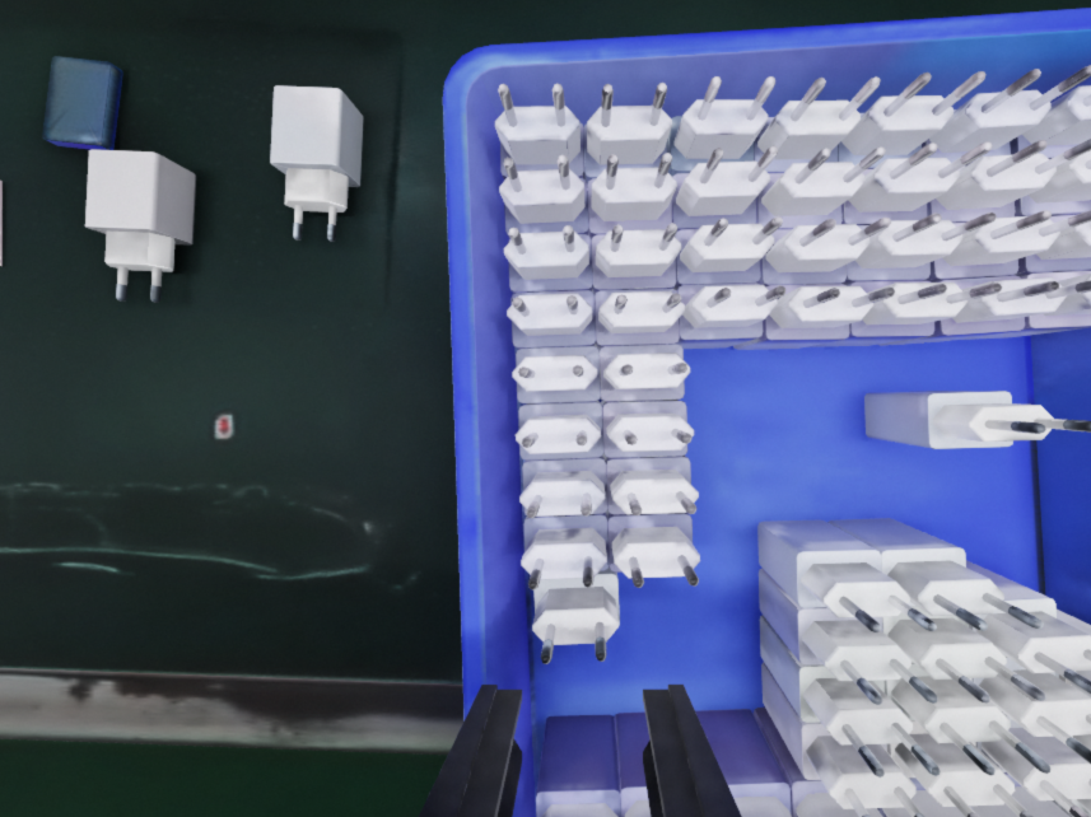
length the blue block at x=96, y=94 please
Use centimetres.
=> Best guess, 5.1 cm.
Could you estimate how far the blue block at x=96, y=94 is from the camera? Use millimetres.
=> 237 mm, roughly.
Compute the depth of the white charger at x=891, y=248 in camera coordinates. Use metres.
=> I'd estimate 0.163 m.
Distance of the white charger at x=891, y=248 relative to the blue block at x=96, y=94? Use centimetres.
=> I get 43.1 cm.
